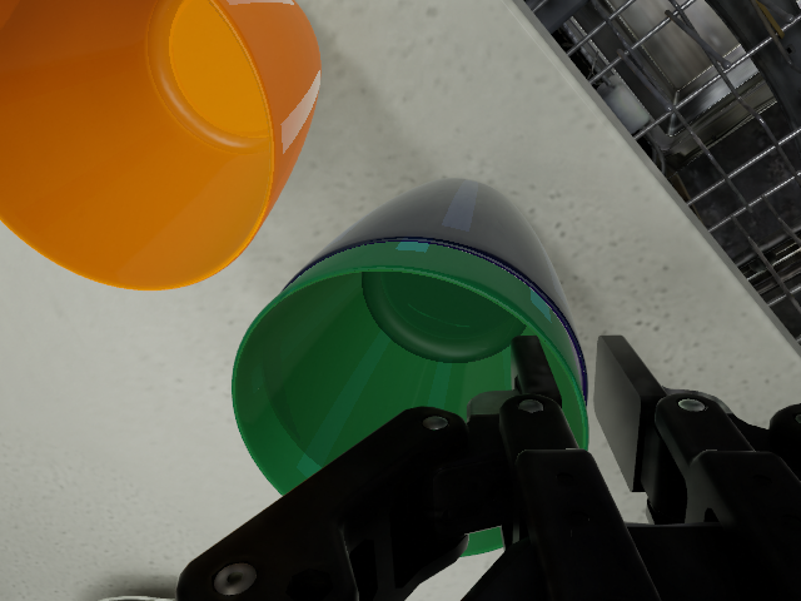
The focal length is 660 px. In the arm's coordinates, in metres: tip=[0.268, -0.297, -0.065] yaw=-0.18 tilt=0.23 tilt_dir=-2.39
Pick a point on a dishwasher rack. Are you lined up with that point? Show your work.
Dishwasher rack: pixel (774, 50)
Where the gripper would land: (564, 352)
Gap right in the picture ≈ 0.148 m
Gap up in the picture ≈ 0.015 m
Picture right, in the arm's axes = (cos(yaw), sin(yaw)) = (cos(-0.18), sin(-0.18)) = (0.984, -0.179)
Picture up, in the arm's axes = (-sin(yaw), cos(yaw)) = (0.179, 0.984)
Move = gap right × picture right + gap up × picture up = 0.148 × (0.984, -0.179) + 0.015 × (0.179, 0.984) = (0.148, -0.012) m
Target = tip + move = (0.268, -0.297) + (0.148, -0.012) = (0.416, -0.309) m
Length of the move = √(0.148² + (-0.012)²) = 0.148 m
Lined up (within 0.02 m)? 0.148 ≥ 0.02, so no
